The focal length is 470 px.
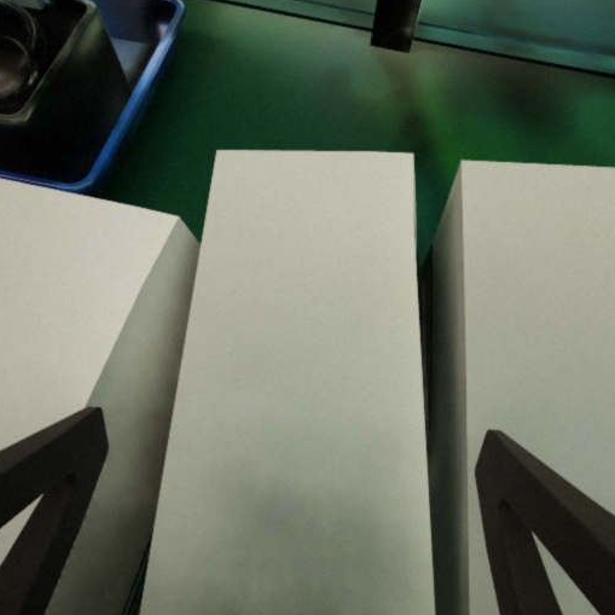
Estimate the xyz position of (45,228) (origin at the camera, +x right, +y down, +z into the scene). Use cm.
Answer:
(-10.2, -3.1, 18.4)

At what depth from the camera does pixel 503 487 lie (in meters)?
0.097

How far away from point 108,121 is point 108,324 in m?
0.497

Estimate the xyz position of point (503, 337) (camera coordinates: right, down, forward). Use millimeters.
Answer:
(69, 11, 165)

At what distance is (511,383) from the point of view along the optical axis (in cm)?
15.9

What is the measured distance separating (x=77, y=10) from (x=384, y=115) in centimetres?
37.4

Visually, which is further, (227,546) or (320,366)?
(320,366)

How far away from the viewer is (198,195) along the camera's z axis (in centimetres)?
55.7

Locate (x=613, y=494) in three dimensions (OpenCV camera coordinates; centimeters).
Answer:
(9.3, 5.7, 14.4)

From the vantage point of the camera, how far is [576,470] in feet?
0.483

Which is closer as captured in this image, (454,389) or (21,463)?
(21,463)

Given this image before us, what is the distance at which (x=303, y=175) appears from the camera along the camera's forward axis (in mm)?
193

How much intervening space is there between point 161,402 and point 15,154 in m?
0.424

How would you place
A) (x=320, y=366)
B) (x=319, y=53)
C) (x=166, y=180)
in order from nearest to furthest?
(x=320, y=366)
(x=166, y=180)
(x=319, y=53)

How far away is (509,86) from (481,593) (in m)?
0.664

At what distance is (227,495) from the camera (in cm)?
14.6

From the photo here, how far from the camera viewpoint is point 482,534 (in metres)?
0.142

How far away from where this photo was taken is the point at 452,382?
18.1 centimetres

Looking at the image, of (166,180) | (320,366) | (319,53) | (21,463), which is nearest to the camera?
(21,463)

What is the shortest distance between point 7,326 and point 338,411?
0.391 feet

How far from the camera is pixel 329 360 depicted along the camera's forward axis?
0.161 m

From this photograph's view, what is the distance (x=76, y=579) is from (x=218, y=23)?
2.375ft
